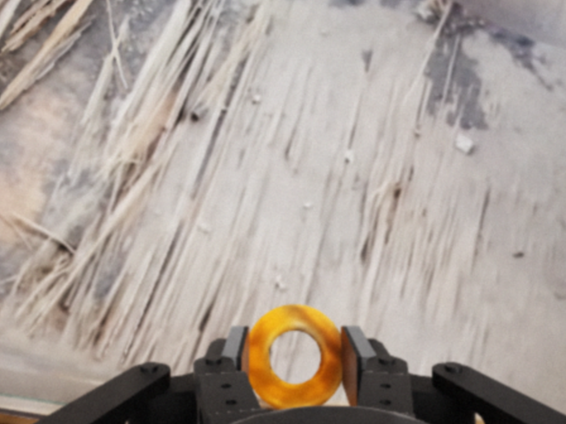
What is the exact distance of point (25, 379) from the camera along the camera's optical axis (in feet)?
1.124

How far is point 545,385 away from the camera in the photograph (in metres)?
0.322

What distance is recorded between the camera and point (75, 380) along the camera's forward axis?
0.340 metres

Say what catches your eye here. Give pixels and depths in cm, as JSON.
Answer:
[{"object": "orange washer", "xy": [259, 346], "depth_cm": 20.0}]

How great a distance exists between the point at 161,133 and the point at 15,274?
14.0 centimetres

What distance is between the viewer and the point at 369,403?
0.117m

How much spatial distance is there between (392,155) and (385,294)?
94 mm

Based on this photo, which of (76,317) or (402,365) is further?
(76,317)

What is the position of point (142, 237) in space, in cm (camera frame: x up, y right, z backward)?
(-1.7, -9.7, -34.8)

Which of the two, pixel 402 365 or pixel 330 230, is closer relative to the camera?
pixel 402 365

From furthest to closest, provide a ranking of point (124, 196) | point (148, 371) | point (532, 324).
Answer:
point (124, 196) → point (532, 324) → point (148, 371)

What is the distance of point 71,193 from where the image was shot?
1.169ft

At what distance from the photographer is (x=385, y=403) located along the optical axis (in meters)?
0.118

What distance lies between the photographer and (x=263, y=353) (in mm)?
200

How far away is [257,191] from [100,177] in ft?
0.371

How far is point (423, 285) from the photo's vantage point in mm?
334

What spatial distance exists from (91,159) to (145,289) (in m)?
0.102

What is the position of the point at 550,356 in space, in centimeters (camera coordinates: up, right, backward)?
(-8.9, 16.6, -32.4)
